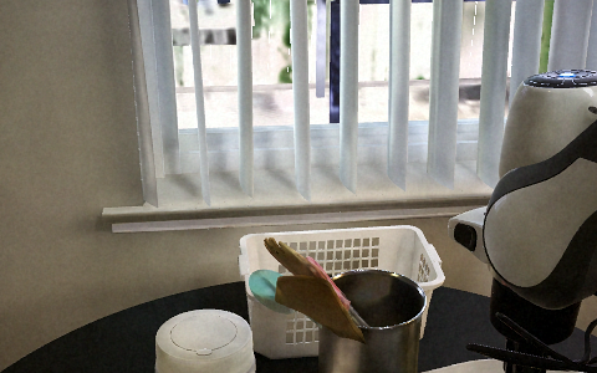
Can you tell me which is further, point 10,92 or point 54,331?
point 54,331

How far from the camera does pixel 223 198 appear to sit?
1.51 meters

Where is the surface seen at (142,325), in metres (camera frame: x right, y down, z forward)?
(-0.235, 0.209, 1.388)

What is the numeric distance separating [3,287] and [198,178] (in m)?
0.37

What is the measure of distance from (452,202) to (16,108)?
2.297ft

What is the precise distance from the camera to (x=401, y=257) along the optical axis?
1.44m

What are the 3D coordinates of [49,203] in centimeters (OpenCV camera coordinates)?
(-39.6, 2.7, 146.6)

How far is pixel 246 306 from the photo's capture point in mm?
1436

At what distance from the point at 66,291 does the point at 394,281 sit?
1.990ft

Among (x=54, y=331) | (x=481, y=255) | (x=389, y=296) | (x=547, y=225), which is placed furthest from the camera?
(x=54, y=331)

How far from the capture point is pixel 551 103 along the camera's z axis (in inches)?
27.50

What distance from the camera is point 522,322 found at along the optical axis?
0.78 meters

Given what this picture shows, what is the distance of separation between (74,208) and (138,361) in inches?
11.91

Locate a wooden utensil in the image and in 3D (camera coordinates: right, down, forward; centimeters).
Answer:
[332, 312], at (3.9, 14.5, 105.9)

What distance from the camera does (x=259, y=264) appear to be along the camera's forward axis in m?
1.41

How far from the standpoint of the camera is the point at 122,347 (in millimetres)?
1334

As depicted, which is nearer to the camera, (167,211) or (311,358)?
(311,358)

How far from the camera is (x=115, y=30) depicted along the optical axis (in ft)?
4.47
